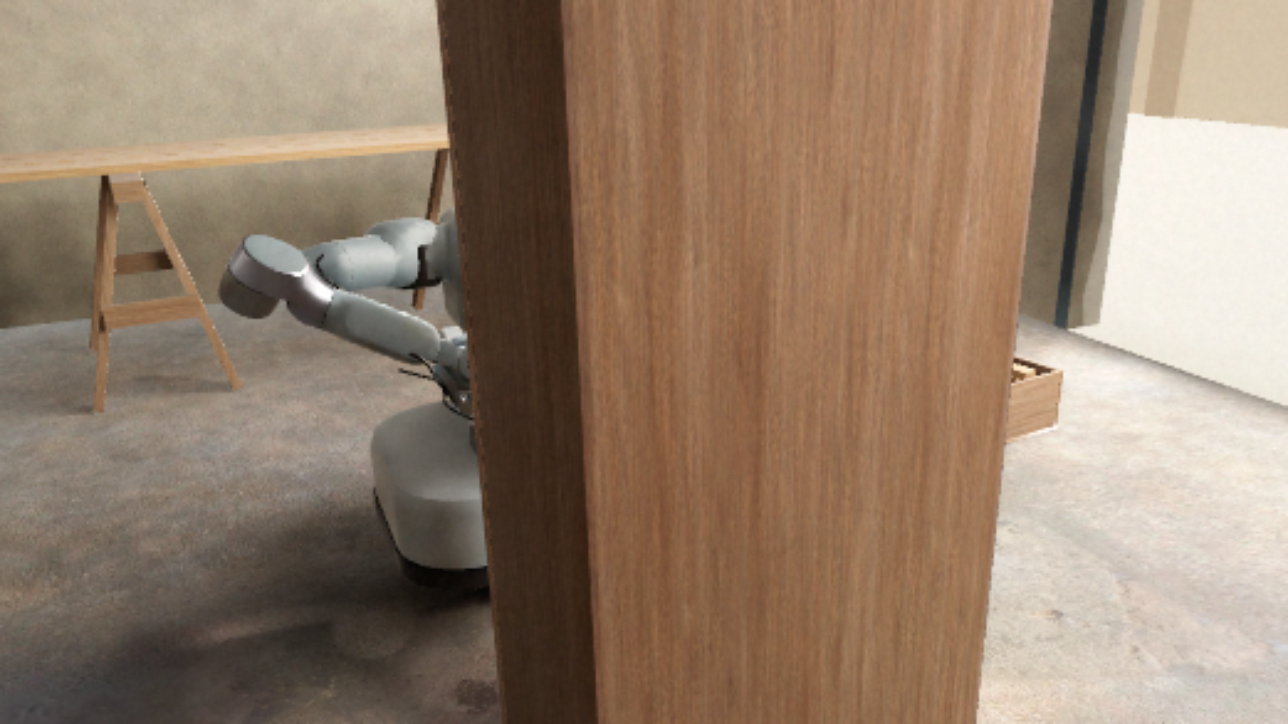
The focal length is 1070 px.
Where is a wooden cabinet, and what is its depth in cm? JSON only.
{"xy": [720, 525], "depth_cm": 132.5}
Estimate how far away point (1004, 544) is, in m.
2.367
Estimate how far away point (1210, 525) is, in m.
2.421
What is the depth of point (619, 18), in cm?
105.8
